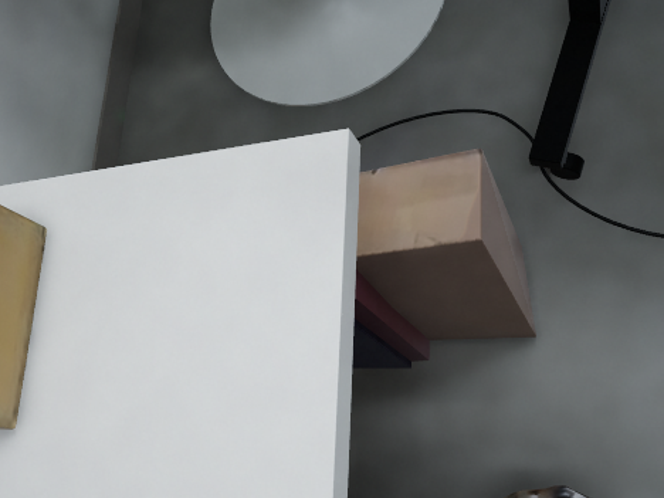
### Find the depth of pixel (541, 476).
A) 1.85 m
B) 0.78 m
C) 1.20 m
C) 1.20 m

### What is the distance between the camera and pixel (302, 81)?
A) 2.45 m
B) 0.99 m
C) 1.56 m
C) 1.56 m

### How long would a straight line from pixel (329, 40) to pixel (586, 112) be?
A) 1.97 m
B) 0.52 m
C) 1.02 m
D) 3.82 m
B) 0.52 m

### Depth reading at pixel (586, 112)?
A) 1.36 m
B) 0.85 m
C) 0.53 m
A) 1.36 m

